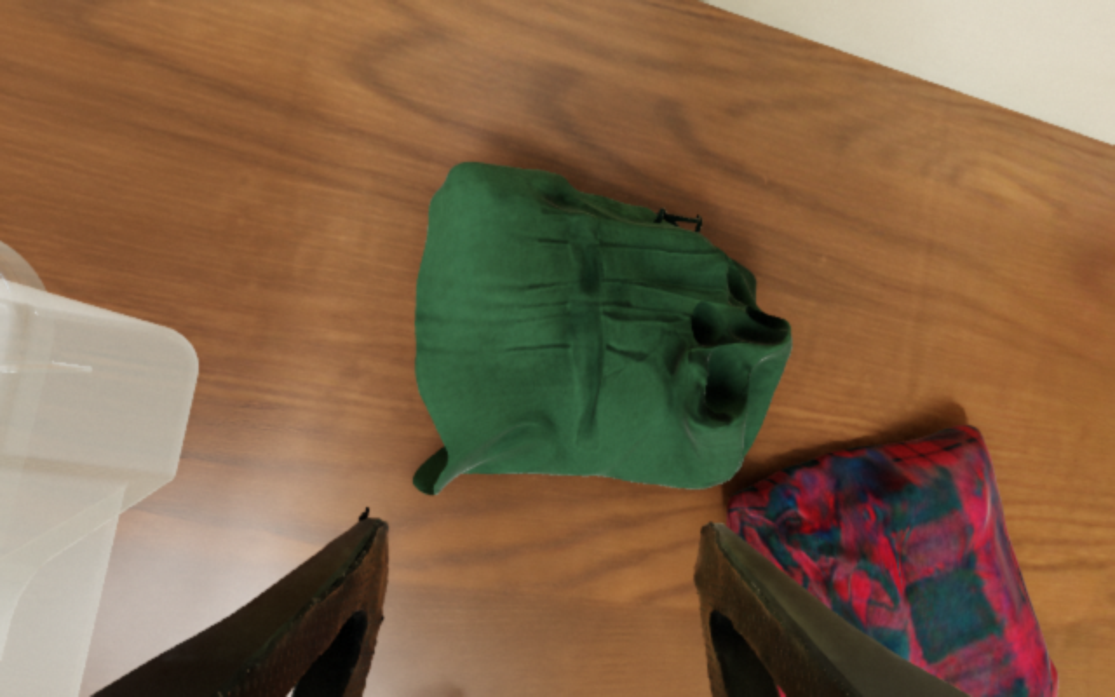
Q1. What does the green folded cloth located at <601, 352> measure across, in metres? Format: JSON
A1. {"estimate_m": 0.161}

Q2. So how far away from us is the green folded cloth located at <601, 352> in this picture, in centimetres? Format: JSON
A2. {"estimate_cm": 23.9}

